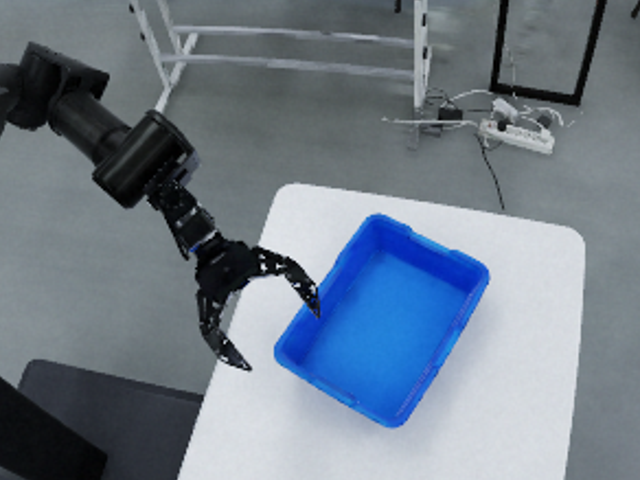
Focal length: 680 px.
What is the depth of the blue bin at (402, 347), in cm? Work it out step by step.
Actual size ≈ 24.1 cm
Edges: (322, 279), (448, 354)
Size in pixels = sqrt((448 - 322)^2 + (354 - 279)^2) = 147 px
Depth = focal length * actual size / size in pixels = 680 * 24.1 / 147 = 111.5 cm
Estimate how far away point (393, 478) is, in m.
1.006
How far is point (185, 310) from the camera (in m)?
2.103
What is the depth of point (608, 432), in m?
1.659
